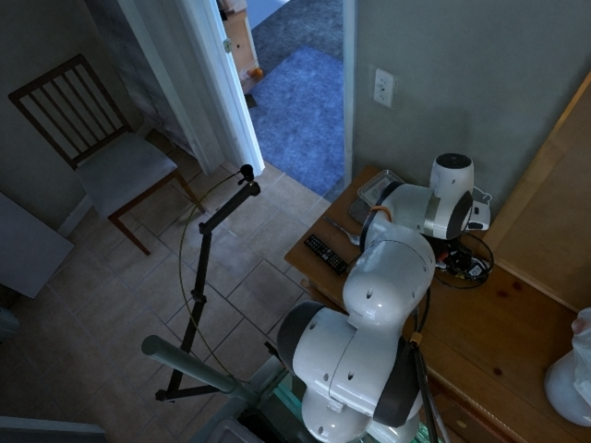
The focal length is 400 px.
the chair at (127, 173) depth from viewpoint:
2.1 m
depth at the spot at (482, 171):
1.1 m
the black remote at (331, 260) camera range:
1.2 m
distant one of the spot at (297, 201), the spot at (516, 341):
the spot at (297, 201)
